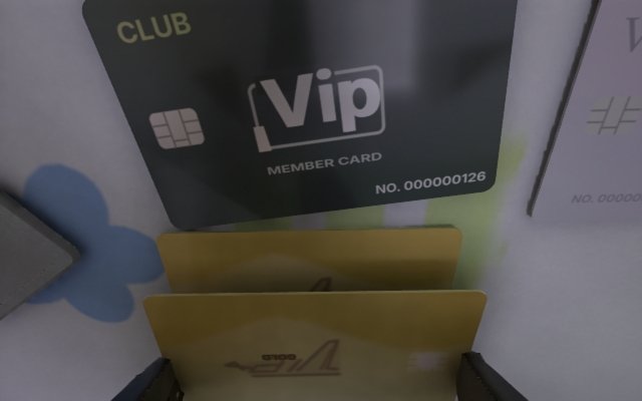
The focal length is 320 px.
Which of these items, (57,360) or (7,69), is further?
(57,360)

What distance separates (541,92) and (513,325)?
77 mm

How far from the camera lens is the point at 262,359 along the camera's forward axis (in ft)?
0.291

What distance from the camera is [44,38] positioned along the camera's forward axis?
0.067 m

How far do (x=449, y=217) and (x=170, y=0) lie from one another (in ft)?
0.272

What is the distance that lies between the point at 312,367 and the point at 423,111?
0.247 ft

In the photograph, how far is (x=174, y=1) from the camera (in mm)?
62

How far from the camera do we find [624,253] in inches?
3.68

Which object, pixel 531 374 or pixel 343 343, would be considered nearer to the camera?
pixel 343 343

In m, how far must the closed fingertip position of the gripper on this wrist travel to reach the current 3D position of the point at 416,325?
0.033

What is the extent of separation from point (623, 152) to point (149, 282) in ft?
0.439

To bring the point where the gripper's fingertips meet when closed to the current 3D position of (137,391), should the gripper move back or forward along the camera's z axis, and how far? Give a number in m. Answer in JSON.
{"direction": "back", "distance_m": 0.017}

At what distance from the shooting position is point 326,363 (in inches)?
3.53

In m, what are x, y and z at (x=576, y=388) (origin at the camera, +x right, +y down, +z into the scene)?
(0.100, 0.074, 0.124)

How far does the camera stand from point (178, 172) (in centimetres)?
7.9

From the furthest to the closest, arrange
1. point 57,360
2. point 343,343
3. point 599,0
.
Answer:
point 57,360
point 343,343
point 599,0

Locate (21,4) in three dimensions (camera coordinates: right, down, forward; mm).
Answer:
(-61, -40, 64)

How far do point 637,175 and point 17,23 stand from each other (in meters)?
0.147

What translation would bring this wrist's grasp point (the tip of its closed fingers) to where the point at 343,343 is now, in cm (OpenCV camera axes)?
(0.7, -1.0, -0.7)

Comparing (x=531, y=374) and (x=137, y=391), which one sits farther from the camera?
(x=531, y=374)

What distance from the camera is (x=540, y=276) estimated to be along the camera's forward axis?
0.097 metres

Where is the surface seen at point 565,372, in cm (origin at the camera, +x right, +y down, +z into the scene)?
(9.2, 6.5, 11.9)

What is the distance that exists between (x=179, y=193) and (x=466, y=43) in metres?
0.075

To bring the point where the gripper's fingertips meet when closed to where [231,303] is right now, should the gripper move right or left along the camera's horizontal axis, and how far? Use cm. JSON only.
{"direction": "left", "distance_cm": 2.1}

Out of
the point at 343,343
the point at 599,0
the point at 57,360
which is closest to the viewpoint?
the point at 599,0

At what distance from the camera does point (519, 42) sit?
0.068m

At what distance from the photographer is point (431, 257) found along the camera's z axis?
91mm
